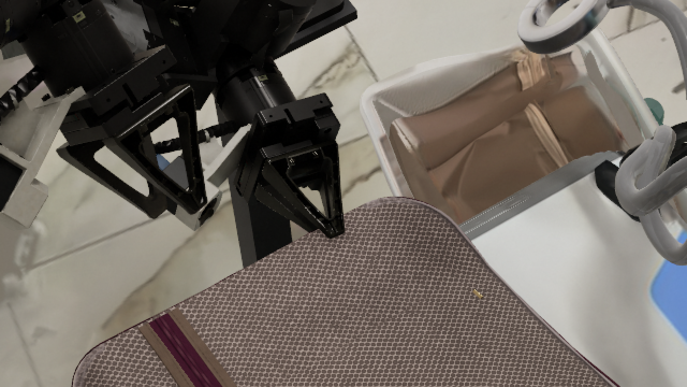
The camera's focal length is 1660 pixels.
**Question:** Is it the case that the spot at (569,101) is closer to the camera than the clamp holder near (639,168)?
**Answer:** no

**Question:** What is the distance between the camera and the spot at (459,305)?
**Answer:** Looks like 4.1 feet.

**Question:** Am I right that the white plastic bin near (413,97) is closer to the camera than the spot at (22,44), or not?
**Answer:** no

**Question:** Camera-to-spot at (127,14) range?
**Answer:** I'd say 4.1 feet.

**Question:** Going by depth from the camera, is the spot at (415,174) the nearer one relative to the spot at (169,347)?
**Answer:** no

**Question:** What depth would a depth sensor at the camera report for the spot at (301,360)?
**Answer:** 4.0 feet or so.

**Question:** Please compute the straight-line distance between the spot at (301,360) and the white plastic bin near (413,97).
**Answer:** Roughly 1.7 feet in a straight line.

